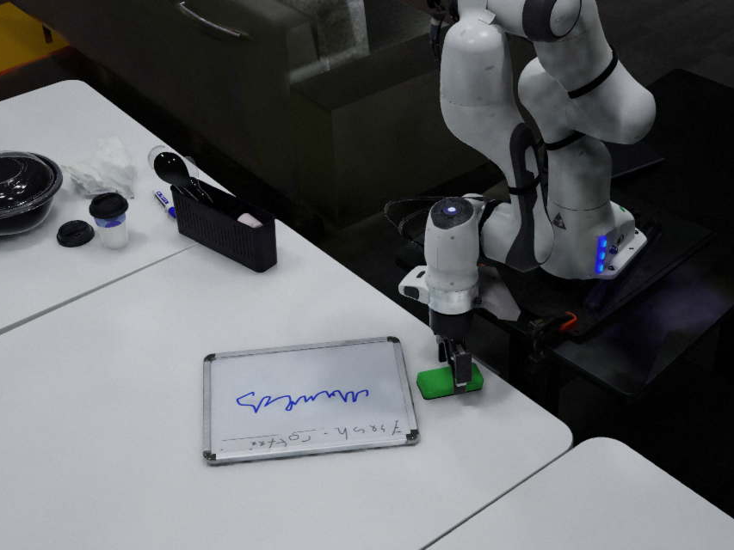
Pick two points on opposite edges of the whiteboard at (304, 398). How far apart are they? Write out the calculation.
Physical size ≈ 35.9 cm
Edge pixels: (203, 409), (410, 388)
Size in pixels = sqrt((410 - 203)^2 + (409 - 388)^2) = 208 px
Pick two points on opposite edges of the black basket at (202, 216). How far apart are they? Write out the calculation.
Physical size ≈ 12.5 cm
Edge pixels: (211, 249), (237, 197)
Size in pixels = sqrt((237 - 211)^2 + (249 - 197)^2) = 58 px
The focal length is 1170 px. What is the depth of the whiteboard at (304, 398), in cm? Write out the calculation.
Depth = focal length * physical size / size in pixels = 1170 * 35.9 / 208 = 201.9 cm
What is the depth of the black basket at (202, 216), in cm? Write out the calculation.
Depth = focal length * physical size / size in pixels = 1170 * 12.5 / 58 = 252.2 cm
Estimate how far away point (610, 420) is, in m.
2.812
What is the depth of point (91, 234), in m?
2.469
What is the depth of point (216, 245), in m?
2.396
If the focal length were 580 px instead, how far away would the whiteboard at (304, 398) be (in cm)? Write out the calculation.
Depth = focal length * physical size / size in pixels = 580 * 35.9 / 208 = 100.1 cm
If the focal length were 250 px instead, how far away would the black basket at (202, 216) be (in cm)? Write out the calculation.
Depth = focal length * physical size / size in pixels = 250 * 12.5 / 58 = 53.9 cm
